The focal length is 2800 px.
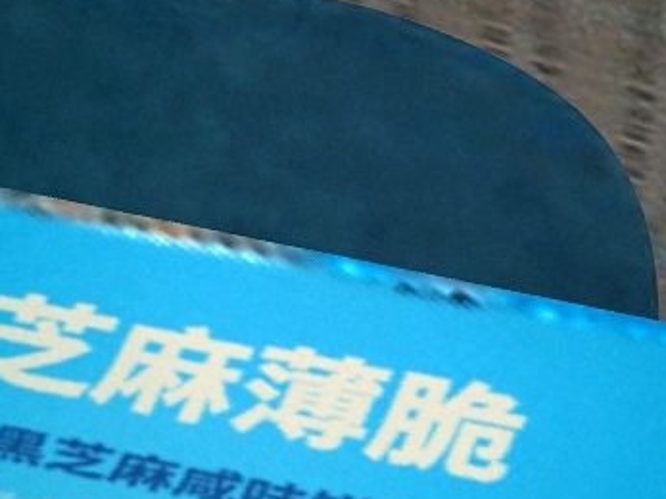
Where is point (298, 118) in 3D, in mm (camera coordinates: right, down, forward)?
(-6, -25, 523)

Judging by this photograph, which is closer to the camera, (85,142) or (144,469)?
(144,469)

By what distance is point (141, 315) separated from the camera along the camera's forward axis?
0.432 meters

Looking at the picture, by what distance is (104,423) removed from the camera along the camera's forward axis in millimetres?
419

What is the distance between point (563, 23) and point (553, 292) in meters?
0.620

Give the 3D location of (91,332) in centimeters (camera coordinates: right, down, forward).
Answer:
(-3.7, 1.3, 43.0)

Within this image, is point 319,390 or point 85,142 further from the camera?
point 85,142

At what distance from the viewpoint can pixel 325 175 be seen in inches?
20.25

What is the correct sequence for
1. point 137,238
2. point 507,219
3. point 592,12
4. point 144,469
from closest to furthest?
point 144,469, point 137,238, point 507,219, point 592,12

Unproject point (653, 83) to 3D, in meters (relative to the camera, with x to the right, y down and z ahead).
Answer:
(0.128, -0.066, 1.119)

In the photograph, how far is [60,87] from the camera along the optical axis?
20.69 inches

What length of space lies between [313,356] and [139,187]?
0.305ft

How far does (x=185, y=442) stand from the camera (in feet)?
1.370

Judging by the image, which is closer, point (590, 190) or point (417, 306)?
point (417, 306)

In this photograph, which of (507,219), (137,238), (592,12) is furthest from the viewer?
(592,12)

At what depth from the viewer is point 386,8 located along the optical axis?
1.136m

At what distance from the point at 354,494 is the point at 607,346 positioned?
48 mm

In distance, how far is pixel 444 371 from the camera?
1.402ft

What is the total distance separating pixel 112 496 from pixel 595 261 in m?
0.127

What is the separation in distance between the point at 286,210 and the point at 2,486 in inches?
4.46

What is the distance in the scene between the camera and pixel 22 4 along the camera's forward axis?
538mm

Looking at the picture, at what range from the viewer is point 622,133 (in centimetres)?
114.8
